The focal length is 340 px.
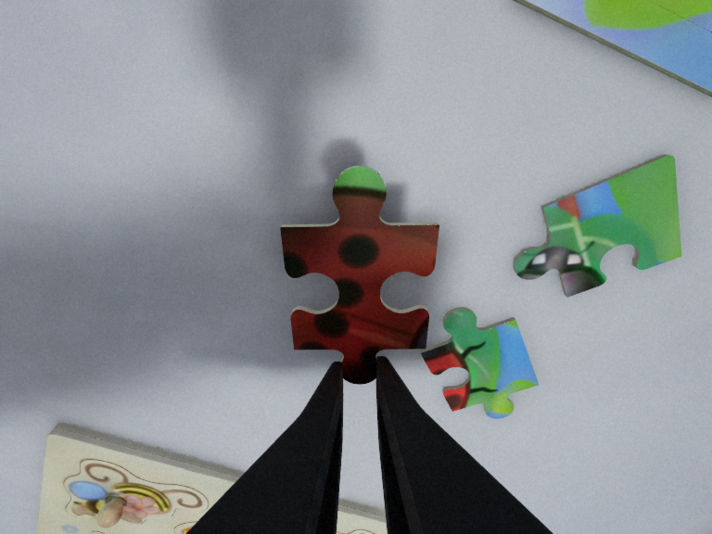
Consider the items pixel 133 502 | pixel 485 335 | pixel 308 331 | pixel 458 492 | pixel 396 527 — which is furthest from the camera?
pixel 133 502

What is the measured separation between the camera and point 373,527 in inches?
8.18

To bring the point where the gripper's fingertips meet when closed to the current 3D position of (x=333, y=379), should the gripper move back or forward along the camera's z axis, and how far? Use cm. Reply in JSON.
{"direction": "back", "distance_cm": 1.7}

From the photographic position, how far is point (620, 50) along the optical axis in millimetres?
97

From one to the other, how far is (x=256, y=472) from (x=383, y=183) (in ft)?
0.217

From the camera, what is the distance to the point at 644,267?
0.129 meters

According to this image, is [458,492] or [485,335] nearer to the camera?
[458,492]

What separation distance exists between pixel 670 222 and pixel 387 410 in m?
0.122

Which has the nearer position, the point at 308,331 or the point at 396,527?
the point at 396,527

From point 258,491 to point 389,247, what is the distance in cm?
6.1

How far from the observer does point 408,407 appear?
0.078 meters

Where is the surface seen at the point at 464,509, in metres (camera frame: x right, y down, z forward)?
(0.016, 0.035, 0.050)

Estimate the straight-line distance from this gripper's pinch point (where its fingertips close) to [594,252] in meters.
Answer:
0.097

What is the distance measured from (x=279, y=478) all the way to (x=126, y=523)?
0.223 metres

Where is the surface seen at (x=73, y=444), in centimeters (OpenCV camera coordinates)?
(-14.0, 8.8, 17.0)

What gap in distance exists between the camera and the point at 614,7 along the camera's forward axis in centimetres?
9.1

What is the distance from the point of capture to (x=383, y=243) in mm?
91

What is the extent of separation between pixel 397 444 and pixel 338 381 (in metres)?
0.033

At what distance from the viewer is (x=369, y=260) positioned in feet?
0.307

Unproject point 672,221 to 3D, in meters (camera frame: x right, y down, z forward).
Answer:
(0.111, -0.016, 0.121)

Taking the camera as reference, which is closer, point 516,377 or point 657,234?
point 657,234

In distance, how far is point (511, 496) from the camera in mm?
52

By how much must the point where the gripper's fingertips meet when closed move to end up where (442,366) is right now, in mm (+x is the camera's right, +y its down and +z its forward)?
(37, 8, 37)

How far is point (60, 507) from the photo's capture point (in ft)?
0.645

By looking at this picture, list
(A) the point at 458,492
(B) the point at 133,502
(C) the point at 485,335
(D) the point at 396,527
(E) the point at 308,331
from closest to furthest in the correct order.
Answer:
(A) the point at 458,492
(D) the point at 396,527
(E) the point at 308,331
(C) the point at 485,335
(B) the point at 133,502

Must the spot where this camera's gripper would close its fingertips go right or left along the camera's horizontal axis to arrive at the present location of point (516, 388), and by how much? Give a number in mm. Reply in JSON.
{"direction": "right", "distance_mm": 74}

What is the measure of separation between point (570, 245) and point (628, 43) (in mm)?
62
